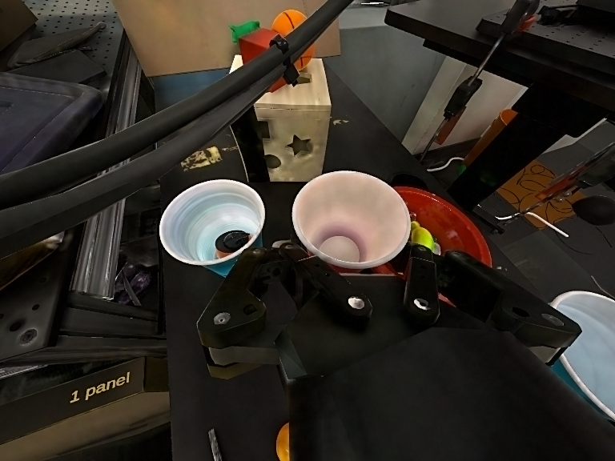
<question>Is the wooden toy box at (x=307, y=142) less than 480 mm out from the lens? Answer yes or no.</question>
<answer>yes</answer>
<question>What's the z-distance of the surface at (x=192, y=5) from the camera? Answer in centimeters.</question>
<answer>44.3 cm</answer>
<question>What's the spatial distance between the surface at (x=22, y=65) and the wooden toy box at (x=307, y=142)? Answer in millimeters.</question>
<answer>493 mm</answer>
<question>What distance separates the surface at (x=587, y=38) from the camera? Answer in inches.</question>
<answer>10.6 in</answer>
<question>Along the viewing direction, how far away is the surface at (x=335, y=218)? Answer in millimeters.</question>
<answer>193 mm</answer>
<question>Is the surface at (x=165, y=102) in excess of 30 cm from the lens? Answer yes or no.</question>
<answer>yes</answer>
